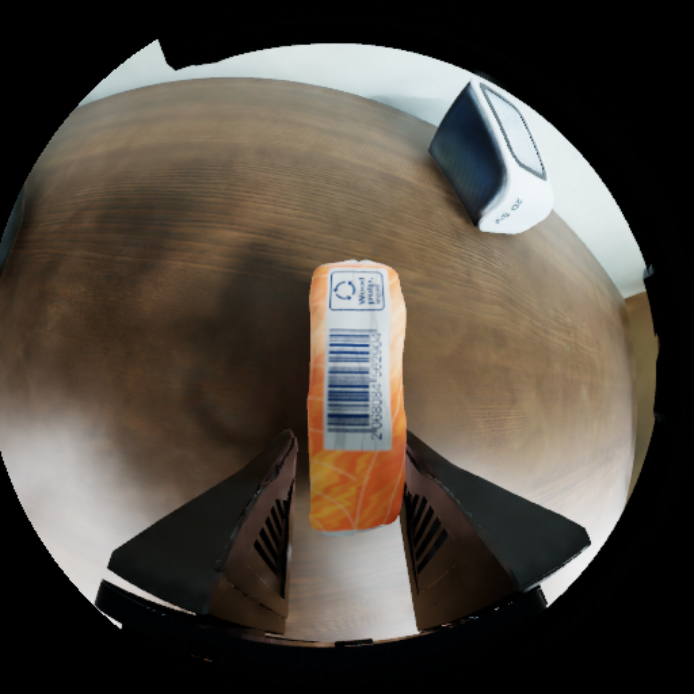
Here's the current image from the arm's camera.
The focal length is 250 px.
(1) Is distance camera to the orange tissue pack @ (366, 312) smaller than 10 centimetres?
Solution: Yep.
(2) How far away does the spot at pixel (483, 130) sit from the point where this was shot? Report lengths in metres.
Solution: About 0.109 metres.
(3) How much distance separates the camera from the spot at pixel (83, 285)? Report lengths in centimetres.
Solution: About 7.6 centimetres.
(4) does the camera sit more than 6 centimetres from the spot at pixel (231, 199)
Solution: Yep.
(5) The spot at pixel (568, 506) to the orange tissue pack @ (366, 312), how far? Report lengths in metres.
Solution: About 0.323 metres.
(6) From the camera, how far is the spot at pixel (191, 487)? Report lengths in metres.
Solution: About 0.081 metres.
